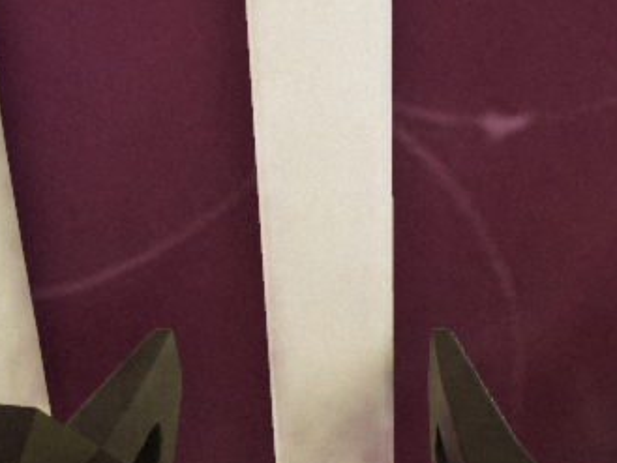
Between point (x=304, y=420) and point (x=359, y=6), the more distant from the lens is point (x=304, y=420).
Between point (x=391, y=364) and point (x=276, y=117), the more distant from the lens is point (x=391, y=364).
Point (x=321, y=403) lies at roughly 13.8 centimetres from the camera.
